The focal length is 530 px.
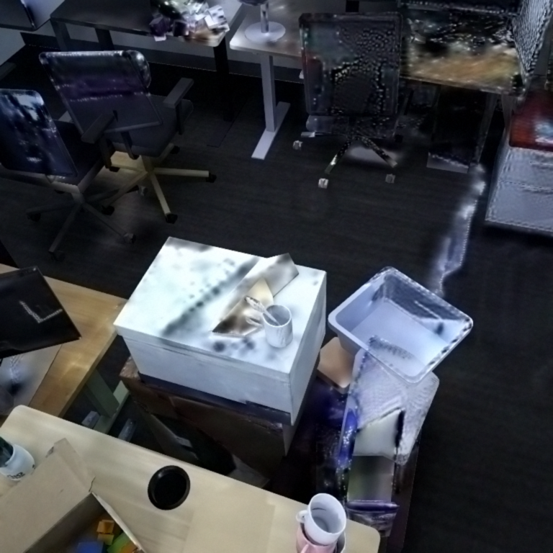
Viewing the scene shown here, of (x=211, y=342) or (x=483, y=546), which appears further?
(x=483, y=546)

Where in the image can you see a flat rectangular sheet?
(279, 273)

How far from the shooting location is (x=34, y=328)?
1425 millimetres

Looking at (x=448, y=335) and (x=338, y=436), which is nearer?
(x=338, y=436)

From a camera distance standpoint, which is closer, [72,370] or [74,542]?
[74,542]

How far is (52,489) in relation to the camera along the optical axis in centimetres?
107.3

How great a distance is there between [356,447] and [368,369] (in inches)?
9.65

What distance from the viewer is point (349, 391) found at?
5.523 feet

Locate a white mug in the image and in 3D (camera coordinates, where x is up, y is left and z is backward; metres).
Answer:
(320,531), at (-0.406, -0.071, -0.852)

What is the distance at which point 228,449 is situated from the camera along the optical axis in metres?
1.852

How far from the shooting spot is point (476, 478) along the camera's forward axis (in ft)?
6.716

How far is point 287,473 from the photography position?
169.4 cm

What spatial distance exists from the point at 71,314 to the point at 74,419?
796 mm

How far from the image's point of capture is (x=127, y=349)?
98.47 inches

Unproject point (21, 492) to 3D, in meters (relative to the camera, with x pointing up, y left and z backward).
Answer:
(-0.436, 0.513, -1.076)

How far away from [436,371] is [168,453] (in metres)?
1.190

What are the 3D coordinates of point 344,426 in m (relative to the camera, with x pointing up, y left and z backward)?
(-0.442, -0.200, -1.573)

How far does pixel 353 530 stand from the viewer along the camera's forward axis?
1088 mm

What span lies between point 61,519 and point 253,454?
860mm
